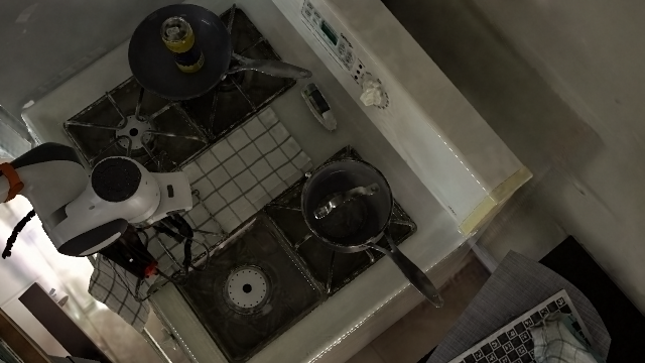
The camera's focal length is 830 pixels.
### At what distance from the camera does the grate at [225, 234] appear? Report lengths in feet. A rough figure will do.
5

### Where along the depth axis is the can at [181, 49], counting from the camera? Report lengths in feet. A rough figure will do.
5

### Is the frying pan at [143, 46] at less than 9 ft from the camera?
Yep.

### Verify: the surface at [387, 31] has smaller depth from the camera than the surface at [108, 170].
Nope.

